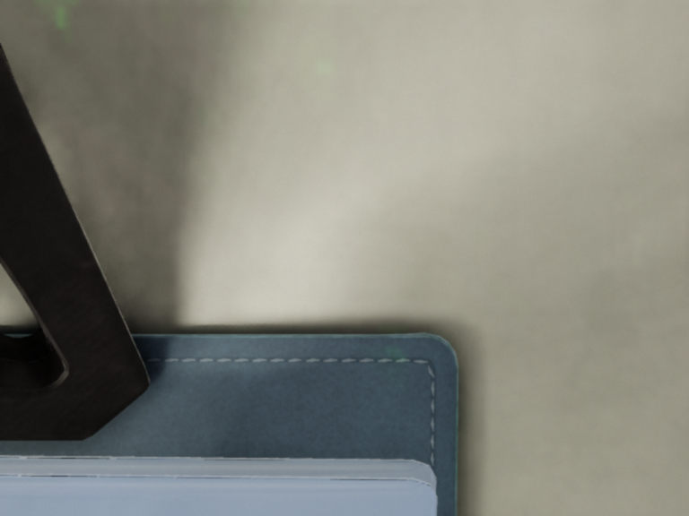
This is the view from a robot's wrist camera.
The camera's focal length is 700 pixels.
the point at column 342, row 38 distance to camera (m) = 0.109
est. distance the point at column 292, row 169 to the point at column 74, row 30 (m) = 0.041
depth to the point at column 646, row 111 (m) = 0.109
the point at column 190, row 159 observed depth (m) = 0.114
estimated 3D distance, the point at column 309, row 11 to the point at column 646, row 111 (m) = 0.054
